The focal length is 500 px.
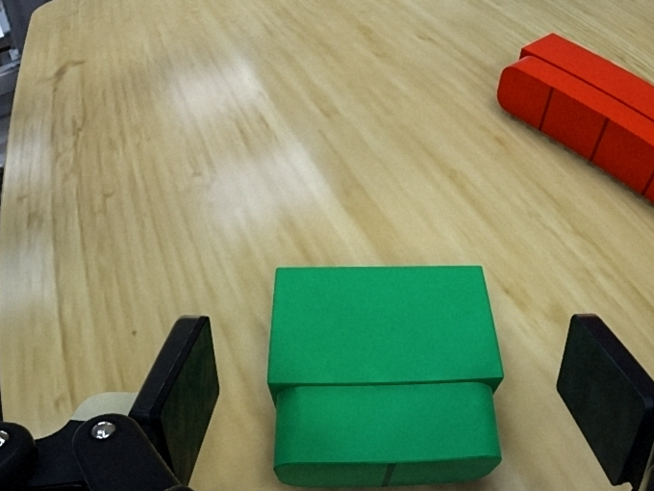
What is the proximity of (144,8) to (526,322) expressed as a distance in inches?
14.83

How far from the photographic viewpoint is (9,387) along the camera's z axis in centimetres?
15.5

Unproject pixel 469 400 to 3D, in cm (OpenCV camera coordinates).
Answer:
(3.7, 4.0, 12.0)

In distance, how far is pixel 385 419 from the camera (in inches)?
4.65

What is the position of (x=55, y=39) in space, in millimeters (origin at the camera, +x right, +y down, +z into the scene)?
(-224, -169, 345)

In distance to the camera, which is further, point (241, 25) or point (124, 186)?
point (241, 25)

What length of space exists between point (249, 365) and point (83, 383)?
61mm

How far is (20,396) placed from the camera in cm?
15.3

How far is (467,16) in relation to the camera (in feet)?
1.103

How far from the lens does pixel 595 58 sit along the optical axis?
238 mm

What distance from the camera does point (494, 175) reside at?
0.720 ft

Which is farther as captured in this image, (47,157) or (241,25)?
(241,25)

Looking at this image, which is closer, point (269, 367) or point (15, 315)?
point (269, 367)

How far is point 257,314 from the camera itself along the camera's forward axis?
17.5 centimetres

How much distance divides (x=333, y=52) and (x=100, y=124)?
14.7cm

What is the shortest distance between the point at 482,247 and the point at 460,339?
2.80 inches

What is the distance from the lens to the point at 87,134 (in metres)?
0.252
